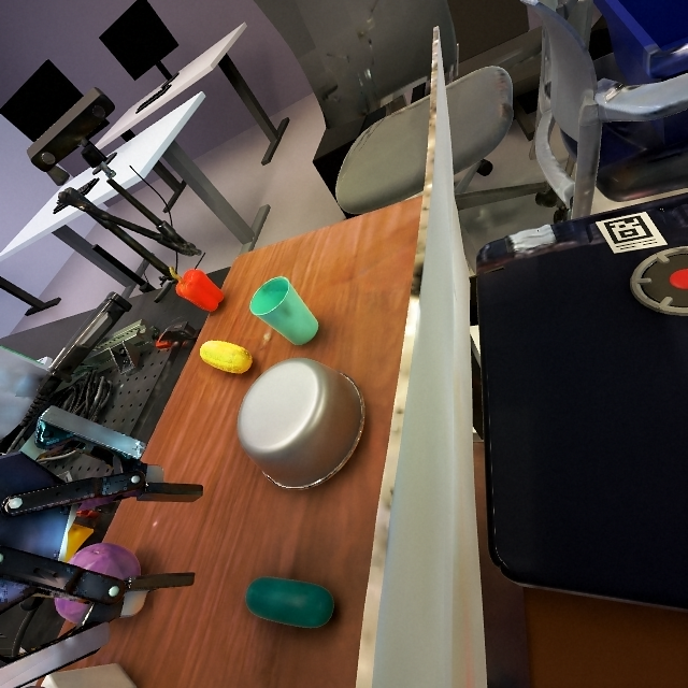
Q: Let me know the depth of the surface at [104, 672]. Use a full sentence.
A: Relative to the camera, the surface at [104, 672] sits at a depth of 29.7 centimetres.
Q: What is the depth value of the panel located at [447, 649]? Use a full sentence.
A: The camera is separated from the panel located at [447, 649] by 19.1 centimetres.
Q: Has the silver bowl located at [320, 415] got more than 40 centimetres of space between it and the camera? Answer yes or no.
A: no
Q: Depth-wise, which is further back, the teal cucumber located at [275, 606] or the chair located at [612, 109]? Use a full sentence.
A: Of the teal cucumber located at [275, 606] and the chair located at [612, 109], the one with the larger depth is the chair.
